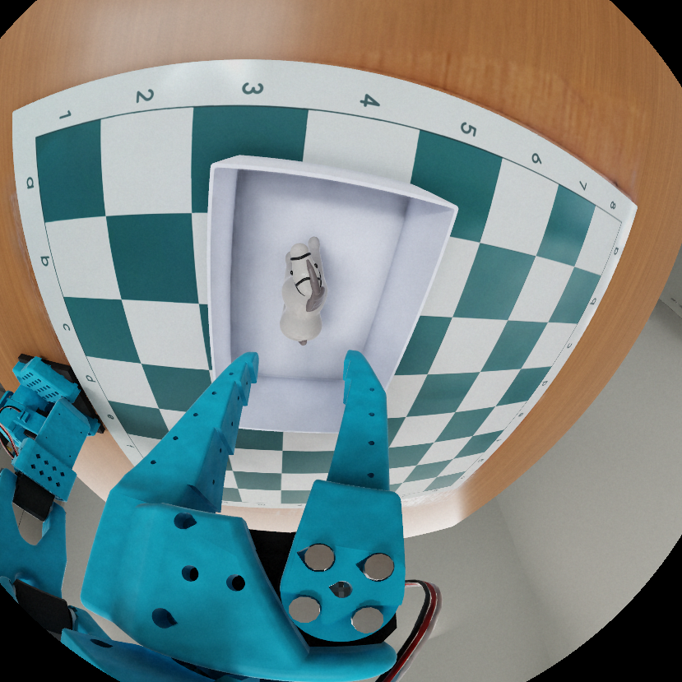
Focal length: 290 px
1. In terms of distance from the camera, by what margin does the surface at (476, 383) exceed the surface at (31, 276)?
0.132 m
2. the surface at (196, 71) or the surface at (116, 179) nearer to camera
the surface at (196, 71)
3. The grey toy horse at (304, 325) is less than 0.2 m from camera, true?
yep
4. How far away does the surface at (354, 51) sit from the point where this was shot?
0.089 m
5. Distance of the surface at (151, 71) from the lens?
0.074 m
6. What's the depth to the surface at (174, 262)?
0.144 m
